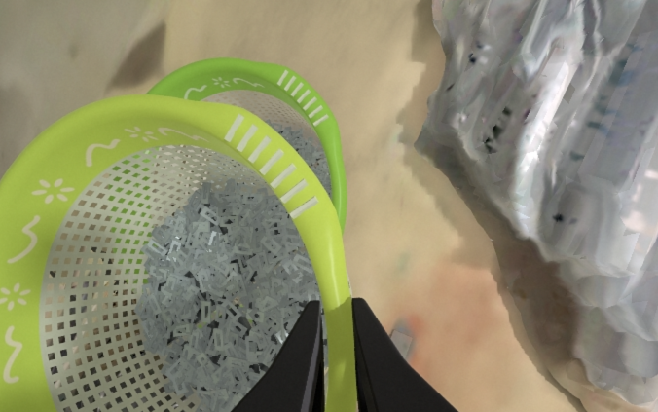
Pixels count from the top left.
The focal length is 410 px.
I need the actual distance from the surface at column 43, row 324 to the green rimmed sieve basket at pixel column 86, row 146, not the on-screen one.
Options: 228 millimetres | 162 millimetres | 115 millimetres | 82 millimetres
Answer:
82 millimetres
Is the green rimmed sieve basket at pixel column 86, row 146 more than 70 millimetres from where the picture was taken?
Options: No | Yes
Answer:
Yes
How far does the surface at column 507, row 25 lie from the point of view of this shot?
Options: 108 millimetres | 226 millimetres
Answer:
226 millimetres
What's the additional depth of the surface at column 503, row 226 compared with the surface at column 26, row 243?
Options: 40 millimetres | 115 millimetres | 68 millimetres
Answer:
68 millimetres
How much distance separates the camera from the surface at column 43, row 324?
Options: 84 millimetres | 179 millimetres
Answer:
179 millimetres
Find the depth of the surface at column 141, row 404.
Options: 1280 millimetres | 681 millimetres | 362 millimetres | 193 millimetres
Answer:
193 millimetres
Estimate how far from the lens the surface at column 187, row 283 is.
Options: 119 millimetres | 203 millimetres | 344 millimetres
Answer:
203 millimetres
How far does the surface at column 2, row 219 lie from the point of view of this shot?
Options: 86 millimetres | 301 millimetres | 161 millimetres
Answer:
161 millimetres
